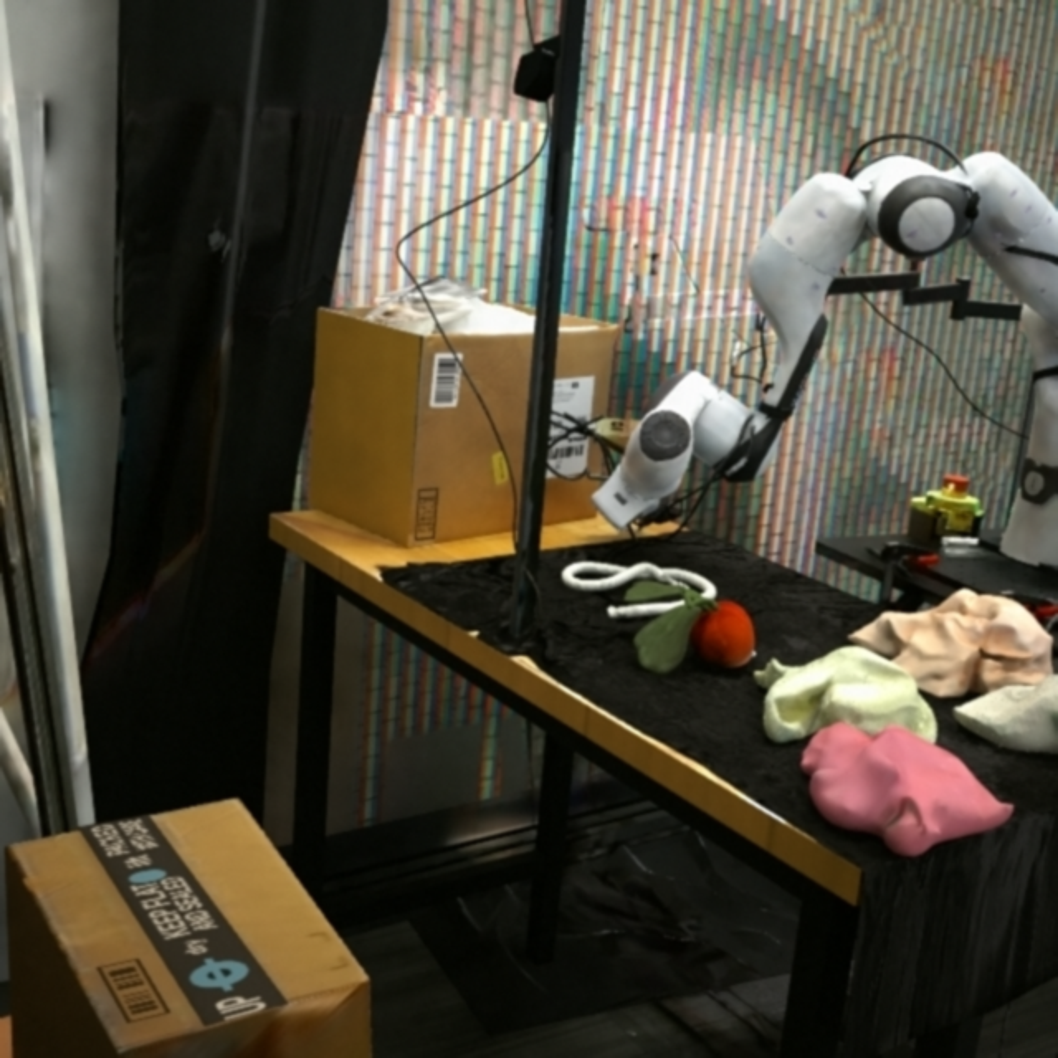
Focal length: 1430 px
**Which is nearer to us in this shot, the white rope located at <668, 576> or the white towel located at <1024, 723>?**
The white towel.

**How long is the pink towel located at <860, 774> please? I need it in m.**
0.19 meters.

